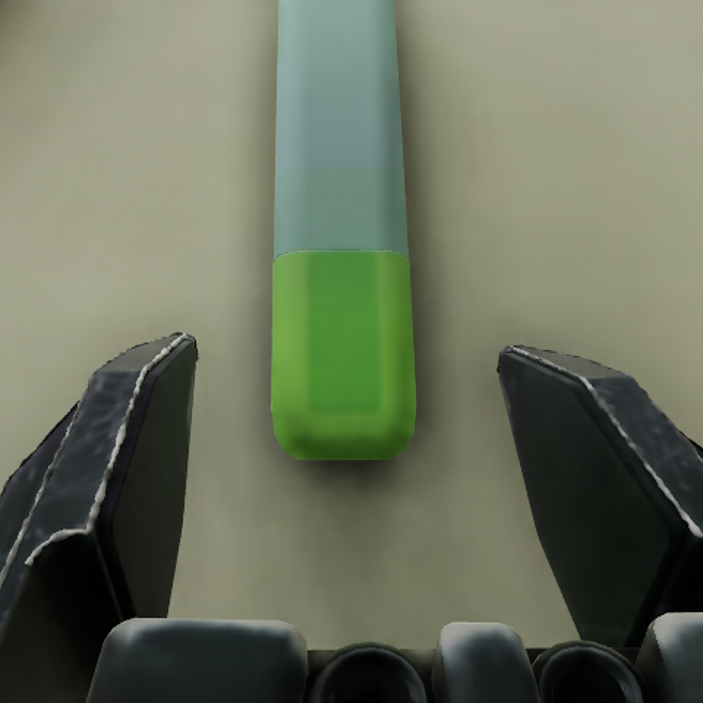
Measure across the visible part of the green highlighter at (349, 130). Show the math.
True size ≈ 2.5 cm
Edges: (275, 130), (401, 130)
Size in the image = 401 − 275 = 126 px
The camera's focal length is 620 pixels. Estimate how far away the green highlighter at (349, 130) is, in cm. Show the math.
Distance = focal length × true size ÷ size in the image = 620 × 2.5 ÷ 126 = 12.3 cm
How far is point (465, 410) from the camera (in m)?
0.124
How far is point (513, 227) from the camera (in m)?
0.133
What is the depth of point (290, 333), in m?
0.113
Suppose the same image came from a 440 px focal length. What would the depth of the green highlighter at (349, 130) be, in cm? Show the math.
Distance = focal length × true size ÷ size in the image = 440 × 2.5 ÷ 126 = 8.7 cm
